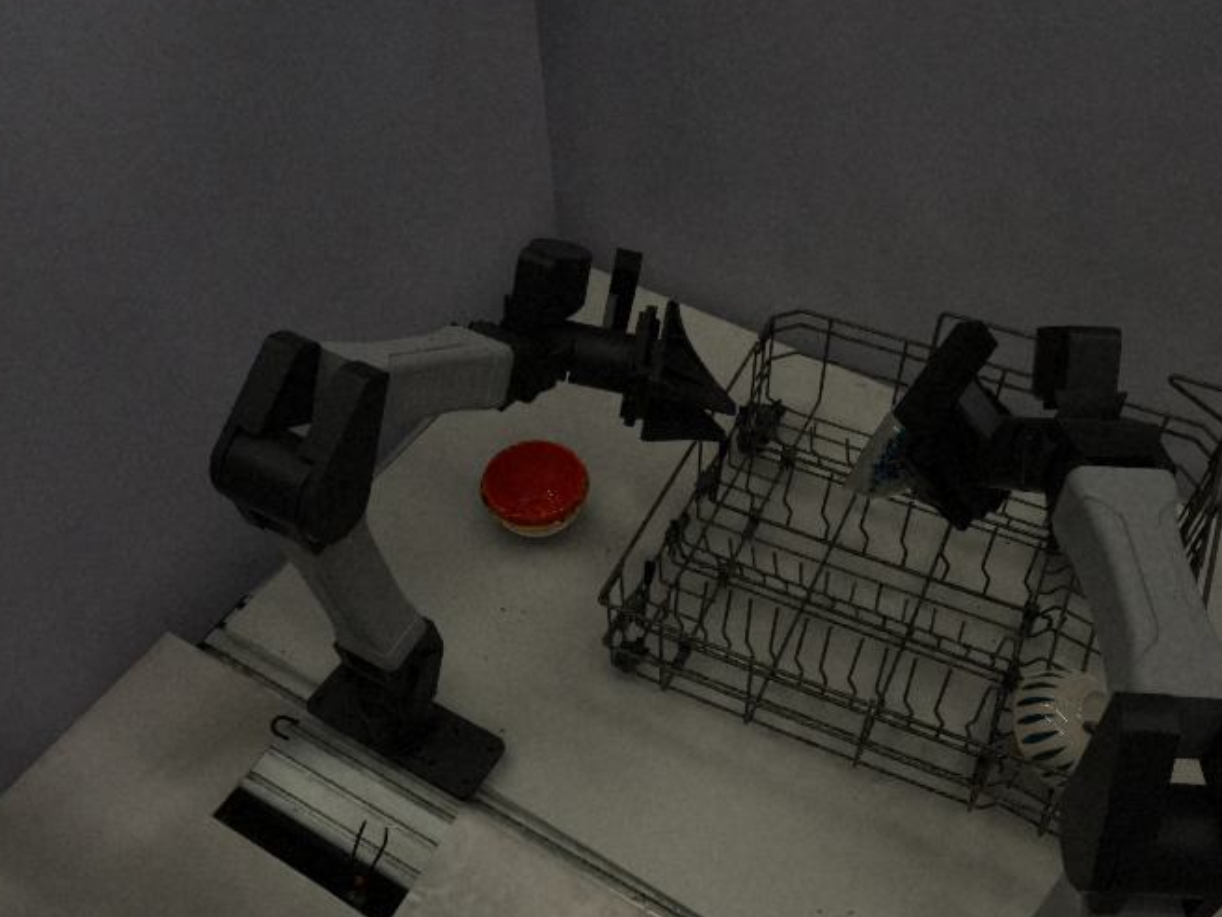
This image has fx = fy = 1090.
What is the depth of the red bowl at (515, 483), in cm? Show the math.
Physical size ≈ 11.1 cm
Opposite edges: (482, 483), (584, 483)
Apparent size = 584 − 482 = 102 px
Distance from the camera = focal length × physical size ÷ apparent size = 1090 × 11.1 ÷ 102 = 118.6 cm
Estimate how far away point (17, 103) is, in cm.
78.3
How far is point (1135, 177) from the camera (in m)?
1.046
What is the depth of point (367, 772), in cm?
106.6
